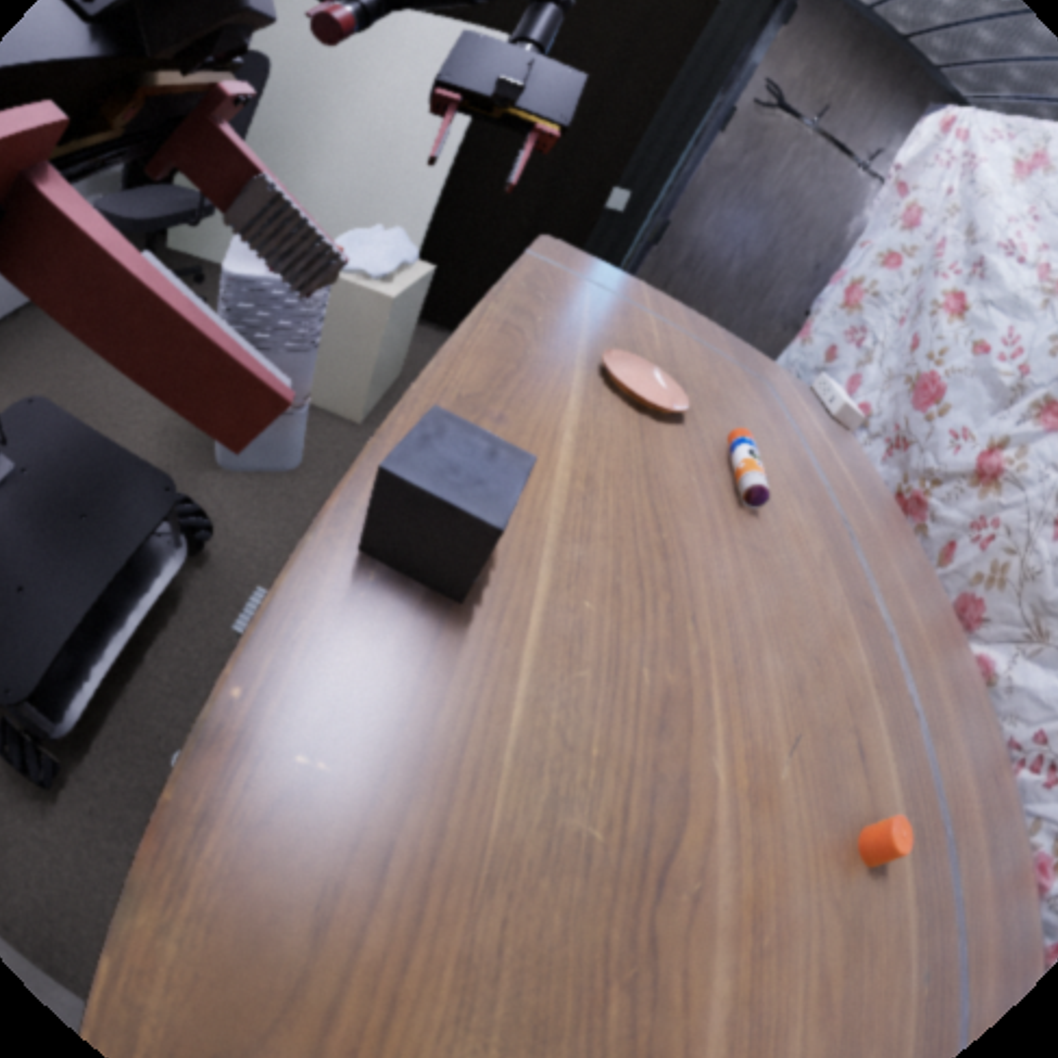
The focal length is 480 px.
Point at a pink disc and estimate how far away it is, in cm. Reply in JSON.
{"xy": [665, 389], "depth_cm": 47.6}
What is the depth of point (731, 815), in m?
0.177
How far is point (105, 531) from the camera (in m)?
0.617
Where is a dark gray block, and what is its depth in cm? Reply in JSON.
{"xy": [429, 531], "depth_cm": 18.3}
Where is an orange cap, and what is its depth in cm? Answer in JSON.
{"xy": [893, 846], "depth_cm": 16.1}
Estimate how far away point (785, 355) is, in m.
1.046
